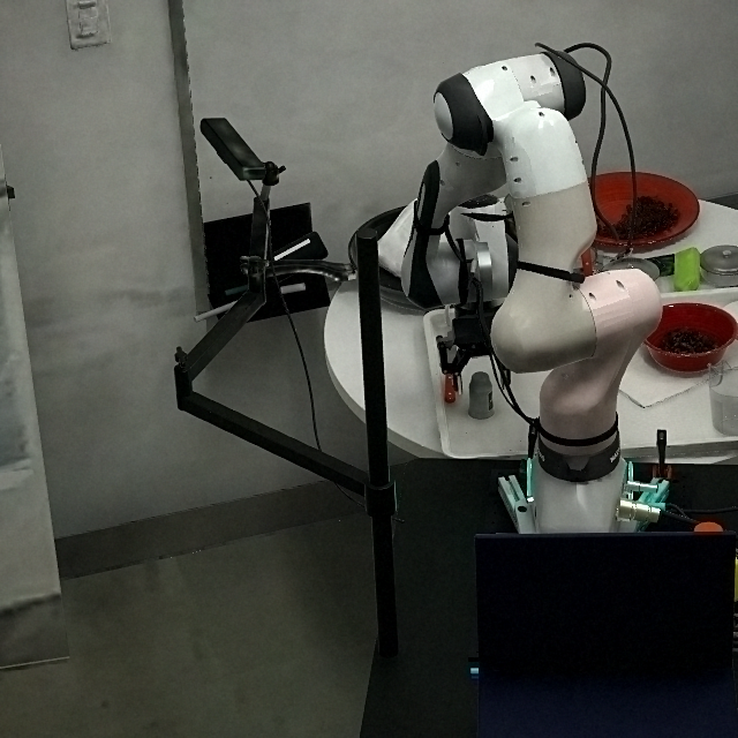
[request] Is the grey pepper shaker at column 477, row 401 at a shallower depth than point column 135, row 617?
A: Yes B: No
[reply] A: Yes
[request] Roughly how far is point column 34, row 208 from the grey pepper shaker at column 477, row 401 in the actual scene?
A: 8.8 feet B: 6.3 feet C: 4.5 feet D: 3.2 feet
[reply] D: 3.2 feet
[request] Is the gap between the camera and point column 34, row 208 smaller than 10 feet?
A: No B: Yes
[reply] A: No
